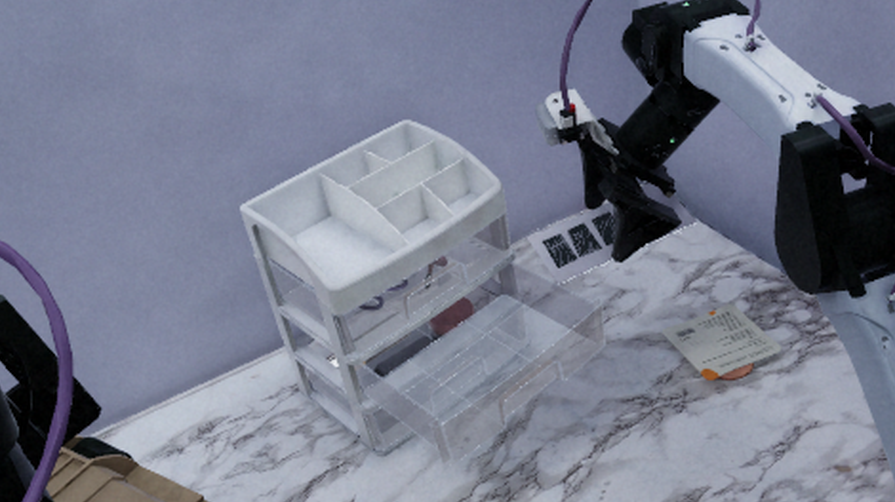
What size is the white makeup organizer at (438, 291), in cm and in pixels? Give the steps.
Actual size ≈ 32.3 cm
Opposite edges: (296, 378), (506, 211)
Apparent size = √((506 - 296)² + (378 - 211)²) = 268 px
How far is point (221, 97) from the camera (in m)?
1.108
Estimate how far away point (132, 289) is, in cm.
113.7
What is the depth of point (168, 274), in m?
1.153
